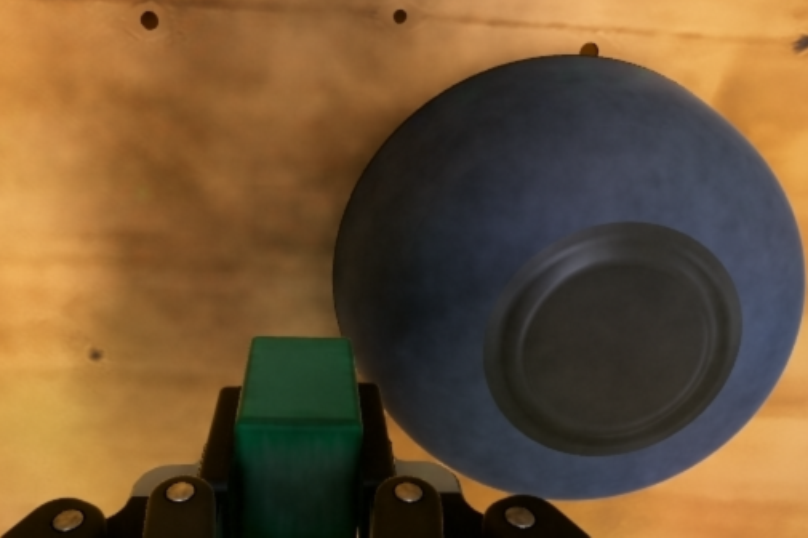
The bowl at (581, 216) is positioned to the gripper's right.
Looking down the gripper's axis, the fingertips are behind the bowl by 47 mm.
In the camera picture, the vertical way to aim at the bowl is up.
